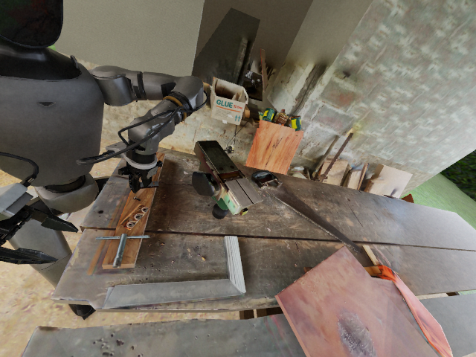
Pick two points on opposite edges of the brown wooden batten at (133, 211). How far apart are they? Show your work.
Actual size ≈ 6.5 cm
Opposite edges: (124, 209), (148, 215)
Size in pixels = √((148 − 124)² + (215 − 209)²) = 25 px
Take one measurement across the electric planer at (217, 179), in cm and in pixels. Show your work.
Actual size ≈ 14.3 cm
Opposite edges: (198, 194), (236, 166)
Size in pixels = √((236 − 198)² + (194 − 166)²) = 47 px
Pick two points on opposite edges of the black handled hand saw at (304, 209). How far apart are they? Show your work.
Actual size ≈ 54.7 cm
Opposite edges: (254, 171), (359, 250)
Size in pixels = √((359 − 254)² + (250 − 171)²) = 131 px
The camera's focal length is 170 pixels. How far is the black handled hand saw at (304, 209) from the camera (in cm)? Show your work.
Depth = focal length × actual size / size in pixels = 170 × 54.7 / 131 = 71.0 cm
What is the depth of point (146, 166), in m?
0.395
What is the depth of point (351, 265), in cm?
56.9
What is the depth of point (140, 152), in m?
0.365
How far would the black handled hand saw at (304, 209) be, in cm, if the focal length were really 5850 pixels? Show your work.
Depth = focal length × actual size / size in pixels = 5850 × 54.7 / 131 = 2442.7 cm
